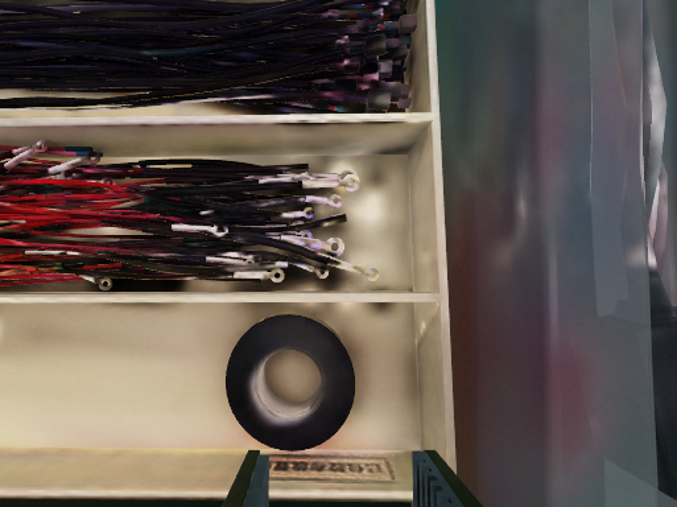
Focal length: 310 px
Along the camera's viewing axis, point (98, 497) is 6 inches out.
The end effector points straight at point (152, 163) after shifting 4 inches left and 5 inches up.
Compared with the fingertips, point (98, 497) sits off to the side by 5 inches left.
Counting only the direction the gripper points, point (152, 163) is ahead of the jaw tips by 4 inches.
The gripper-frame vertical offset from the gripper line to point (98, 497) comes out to 2 inches down.
